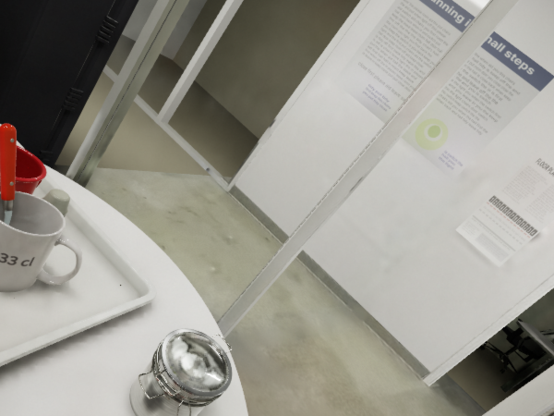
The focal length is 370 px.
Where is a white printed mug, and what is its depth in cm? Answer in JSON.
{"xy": [30, 238], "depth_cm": 42.5}
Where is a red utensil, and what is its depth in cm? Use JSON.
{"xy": [10, 140], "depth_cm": 42.1}
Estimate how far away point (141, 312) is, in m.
0.588
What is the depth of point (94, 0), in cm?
141.1
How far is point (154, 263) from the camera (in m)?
0.703
